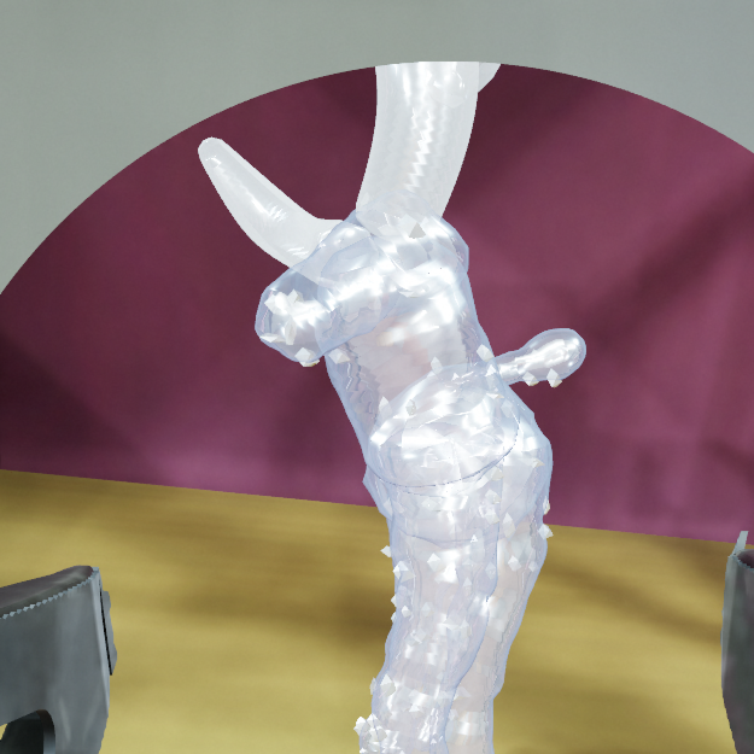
The forward offset of point (100,247) from the gripper's fingertips along the gripper's axis is 231 mm.
In the wrist camera view, aligning the jaws with point (537,139) takes a move of 28 mm right and 19 mm up.
Seen from the wrist camera, point (100,247) is offset from the fingertips by 108 mm left.
